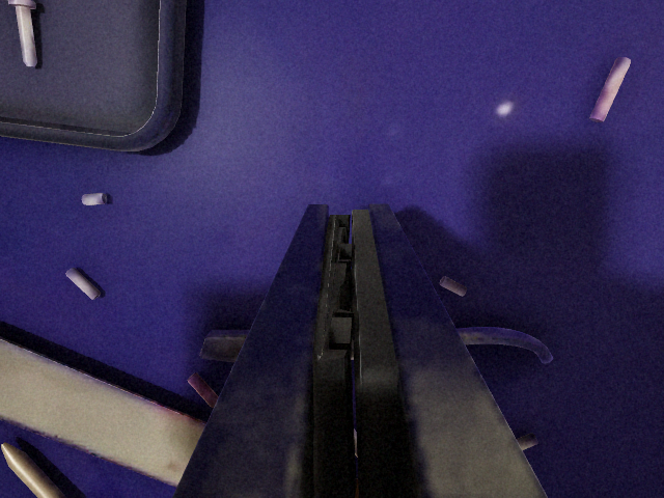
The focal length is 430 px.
<question>What's the camera's distance to the silver nippers at pixel <467, 335>?
A. 10.8 centimetres
B. 21.2 centimetres</question>
<answer>A.</answer>
<question>What's the camera depth reading for the spot at <257, 180>?
A. 4.3 centimetres
B. 10.9 centimetres
C. 6.9 centimetres</question>
<answer>B.</answer>
<question>Which of these two is further from the camera: the black handled screwdriver at pixel <28, 471>, the insulation scrap at pixel <625, 61>?
A. the insulation scrap
B. the black handled screwdriver</question>
<answer>B.</answer>
<question>If I'm looking through this camera, how far away is the spot at <16, 47>?
A. 7.0 centimetres
B. 15.0 centimetres
C. 10.2 centimetres</question>
<answer>C.</answer>
<question>Give me the range from the camera to the spot at <305, 76>.
A. 10.4 centimetres
B. 20.7 centimetres
C. 5.2 centimetres</question>
<answer>A.</answer>
<question>How far back from the lens is the spot at <465, 238>?
A. 11.0 centimetres
B. 19.4 centimetres</question>
<answer>A.</answer>
<question>From this vantage point, how far off is the spot at <177, 322>?
A. 19.1 centimetres
B. 11.7 centimetres</question>
<answer>B.</answer>
<question>Along the viewing direction, how far away is the spot at <603, 56>?
A. 10.1 centimetres
B. 18.1 centimetres</question>
<answer>A.</answer>
